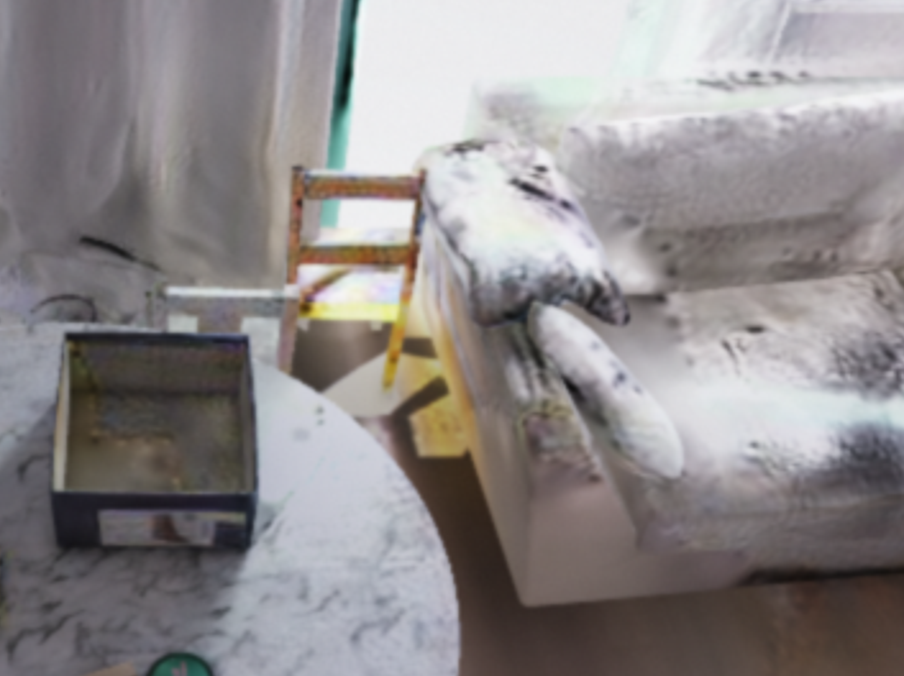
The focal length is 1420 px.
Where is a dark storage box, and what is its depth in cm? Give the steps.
Location: (129, 418)
Edges: (51, 440), (258, 440)
Size in the image = 258 − 51 = 207 px
True size ≈ 28.0 cm
Distance = focal length × true size / size in the image = 1420 × 28.0 / 207 = 192.1 cm
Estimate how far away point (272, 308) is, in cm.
264.1
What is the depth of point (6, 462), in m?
2.00
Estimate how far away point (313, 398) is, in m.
2.15
